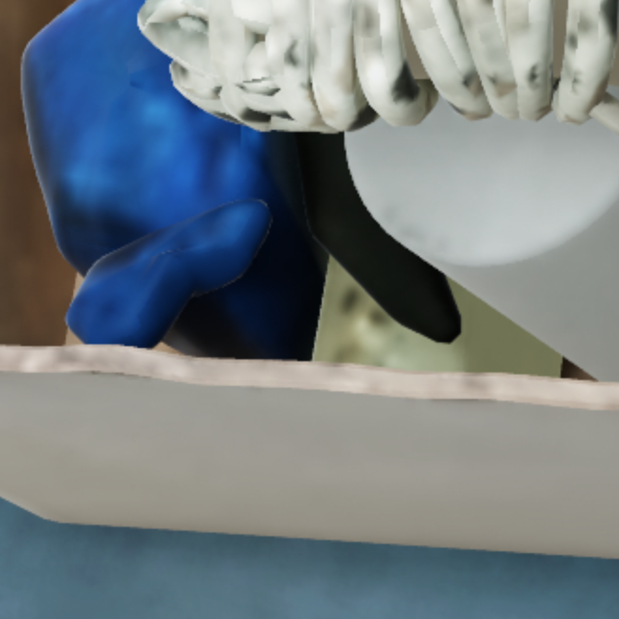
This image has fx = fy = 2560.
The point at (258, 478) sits 43cm from the camera.
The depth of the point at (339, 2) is 34cm.
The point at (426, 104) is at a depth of 35cm.
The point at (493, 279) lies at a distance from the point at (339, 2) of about 6cm.
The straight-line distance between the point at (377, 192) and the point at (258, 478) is 7cm.
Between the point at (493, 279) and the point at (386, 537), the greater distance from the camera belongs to the point at (386, 537).
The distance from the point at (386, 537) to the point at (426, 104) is 13cm.
